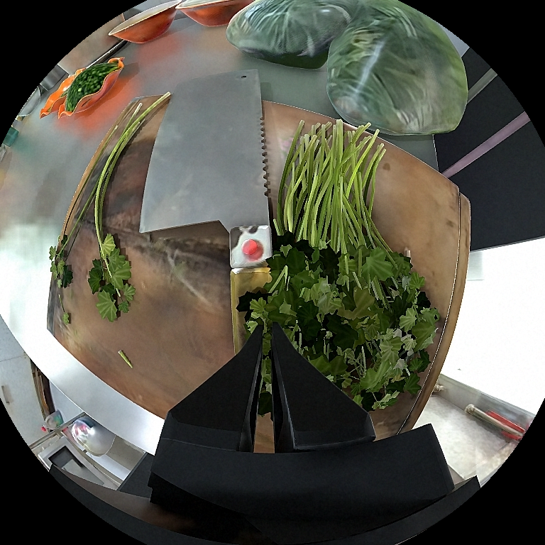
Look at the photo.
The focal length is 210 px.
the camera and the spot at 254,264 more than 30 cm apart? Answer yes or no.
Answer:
No.
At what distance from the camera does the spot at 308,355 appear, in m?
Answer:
Depth: 0.113 m.
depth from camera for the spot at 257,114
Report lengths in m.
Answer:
The depth is 0.143 m.
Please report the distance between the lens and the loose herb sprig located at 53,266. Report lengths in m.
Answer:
Its depth is about 0.131 m.
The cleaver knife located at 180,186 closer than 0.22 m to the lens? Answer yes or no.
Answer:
Yes.
